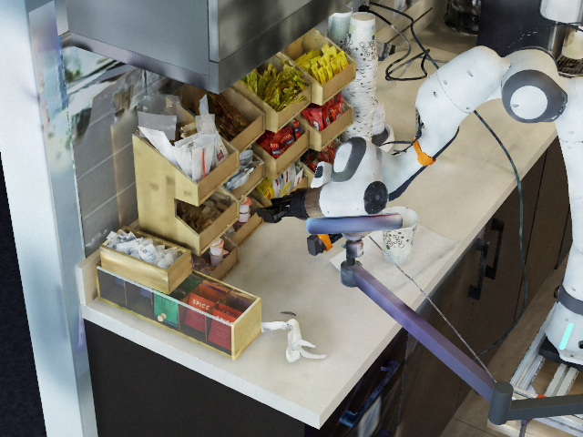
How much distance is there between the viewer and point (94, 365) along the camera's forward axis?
239.3cm

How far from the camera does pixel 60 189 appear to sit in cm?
210.9

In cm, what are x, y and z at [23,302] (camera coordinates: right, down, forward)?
(-92.6, 29.1, 362.0)

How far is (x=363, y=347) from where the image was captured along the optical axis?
2.202 metres

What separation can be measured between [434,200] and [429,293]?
0.291m

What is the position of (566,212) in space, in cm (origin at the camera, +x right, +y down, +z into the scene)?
(92.8, -2.0, 354.3)

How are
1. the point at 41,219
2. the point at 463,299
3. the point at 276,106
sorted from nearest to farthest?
the point at 41,219 → the point at 276,106 → the point at 463,299

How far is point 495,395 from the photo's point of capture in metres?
1.639

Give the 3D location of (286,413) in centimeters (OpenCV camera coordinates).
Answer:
(-1.0, 39.0, 209.4)

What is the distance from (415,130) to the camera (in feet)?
9.606

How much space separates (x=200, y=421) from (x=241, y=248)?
0.426 meters

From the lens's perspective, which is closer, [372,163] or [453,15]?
[372,163]

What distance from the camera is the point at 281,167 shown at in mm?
2485

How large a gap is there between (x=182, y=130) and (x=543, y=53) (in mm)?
751

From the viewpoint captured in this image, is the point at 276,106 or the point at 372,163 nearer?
the point at 372,163

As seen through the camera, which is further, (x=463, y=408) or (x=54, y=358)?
(x=463, y=408)

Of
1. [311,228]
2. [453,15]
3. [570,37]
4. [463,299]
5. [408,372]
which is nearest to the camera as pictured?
[311,228]

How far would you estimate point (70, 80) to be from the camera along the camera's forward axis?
2.019 meters

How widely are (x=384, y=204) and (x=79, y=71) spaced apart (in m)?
0.671

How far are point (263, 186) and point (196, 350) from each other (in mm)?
515

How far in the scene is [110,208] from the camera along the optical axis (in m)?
2.276

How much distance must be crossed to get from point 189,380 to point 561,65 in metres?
1.638

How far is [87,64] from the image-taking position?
2048 millimetres
